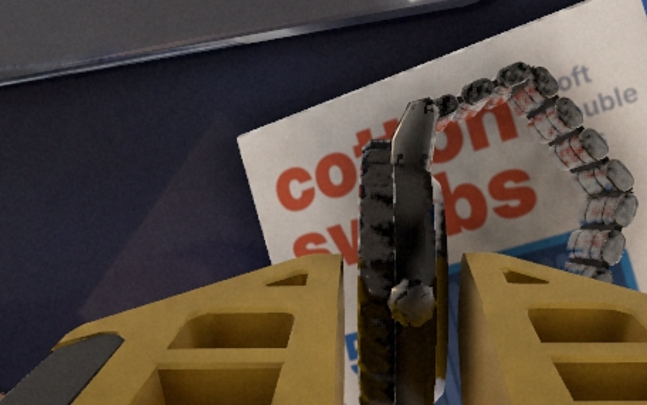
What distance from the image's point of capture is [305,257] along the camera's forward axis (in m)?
0.09

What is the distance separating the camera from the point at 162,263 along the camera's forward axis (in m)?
0.17

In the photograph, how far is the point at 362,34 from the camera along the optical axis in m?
0.15

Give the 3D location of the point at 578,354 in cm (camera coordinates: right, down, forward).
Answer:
(2.2, 1.3, 6.3)

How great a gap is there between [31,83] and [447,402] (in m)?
0.12

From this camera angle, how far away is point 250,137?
0.460ft

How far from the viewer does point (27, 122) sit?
18.4 cm

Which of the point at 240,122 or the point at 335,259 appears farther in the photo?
the point at 240,122

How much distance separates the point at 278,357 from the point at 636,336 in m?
0.04

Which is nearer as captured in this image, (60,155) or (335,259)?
(335,259)

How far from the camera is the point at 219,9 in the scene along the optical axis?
0.15 metres

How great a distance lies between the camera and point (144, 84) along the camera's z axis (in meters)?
0.17

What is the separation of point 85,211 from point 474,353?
0.403 ft

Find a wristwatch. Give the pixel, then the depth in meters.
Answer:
(416, 205), 0.089 meters

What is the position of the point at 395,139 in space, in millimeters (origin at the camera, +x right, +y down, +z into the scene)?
(9, -8, 95)

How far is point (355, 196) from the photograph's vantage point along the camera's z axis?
133 millimetres

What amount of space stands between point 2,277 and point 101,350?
0.457ft
